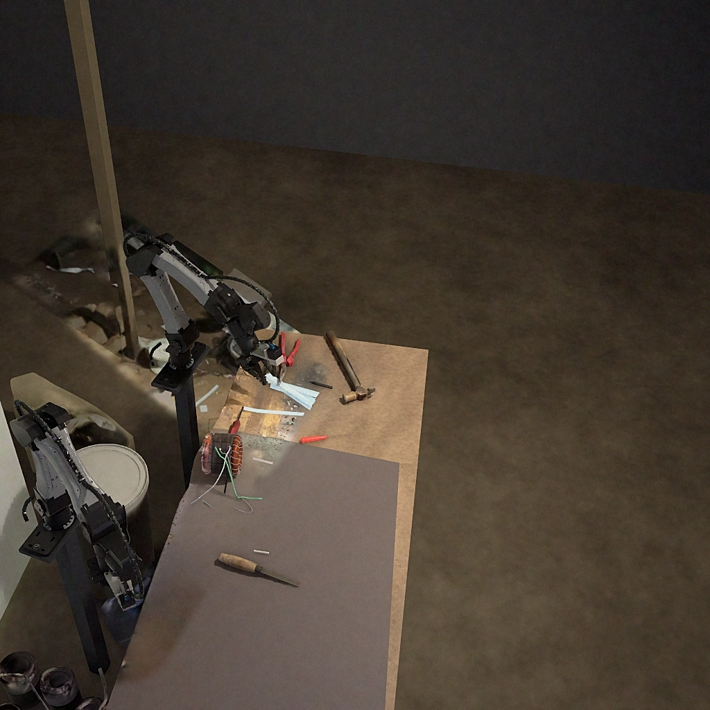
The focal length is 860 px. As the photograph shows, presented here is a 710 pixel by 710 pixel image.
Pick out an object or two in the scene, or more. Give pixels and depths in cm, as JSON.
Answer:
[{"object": "hammer", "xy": [337, 347], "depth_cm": 261.8}, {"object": "copper wound stator", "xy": [213, 457], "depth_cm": 218.6}]

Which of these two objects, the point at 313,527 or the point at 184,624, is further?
the point at 313,527

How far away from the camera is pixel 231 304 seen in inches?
90.45

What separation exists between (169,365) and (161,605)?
0.793 meters

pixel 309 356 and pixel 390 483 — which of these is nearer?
pixel 390 483

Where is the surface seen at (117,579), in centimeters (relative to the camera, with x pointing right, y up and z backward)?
(-51.7, -48.9, -187.3)

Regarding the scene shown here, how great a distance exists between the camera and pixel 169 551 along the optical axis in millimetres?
2075

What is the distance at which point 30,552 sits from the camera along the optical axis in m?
2.049

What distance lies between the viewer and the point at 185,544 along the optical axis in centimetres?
209.2

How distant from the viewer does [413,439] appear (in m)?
2.392

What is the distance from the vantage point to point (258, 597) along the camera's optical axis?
6.550 ft

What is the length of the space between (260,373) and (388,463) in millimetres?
426

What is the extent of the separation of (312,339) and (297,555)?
2.615ft

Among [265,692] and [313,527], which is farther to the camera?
[313,527]

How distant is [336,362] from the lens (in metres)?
2.609

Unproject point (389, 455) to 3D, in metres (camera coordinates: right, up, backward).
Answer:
(0.093, -0.273, -2.345)

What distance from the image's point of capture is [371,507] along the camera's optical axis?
7.243 ft

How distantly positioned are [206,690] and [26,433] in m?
0.659
